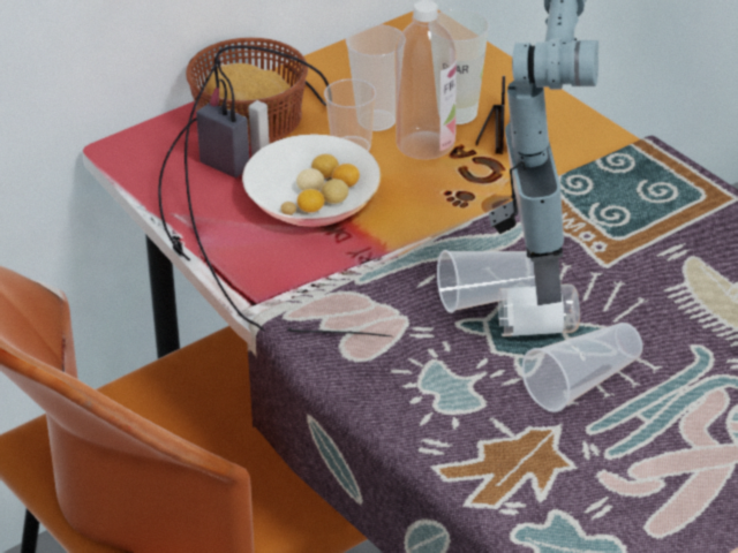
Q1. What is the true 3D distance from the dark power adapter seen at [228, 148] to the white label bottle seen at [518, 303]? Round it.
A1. In the real scene, the dark power adapter seen at [228, 148] and the white label bottle seen at [518, 303] are separated by 0.5 m, point to point.

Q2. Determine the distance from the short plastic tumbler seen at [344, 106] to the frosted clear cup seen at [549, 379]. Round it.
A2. A string stretched from the short plastic tumbler seen at [344, 106] to the frosted clear cup seen at [549, 379] would measure 0.6 m.

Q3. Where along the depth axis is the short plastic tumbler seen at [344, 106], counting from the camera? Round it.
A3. In this image, the depth of the short plastic tumbler seen at [344, 106] is roughly 3.0 m.

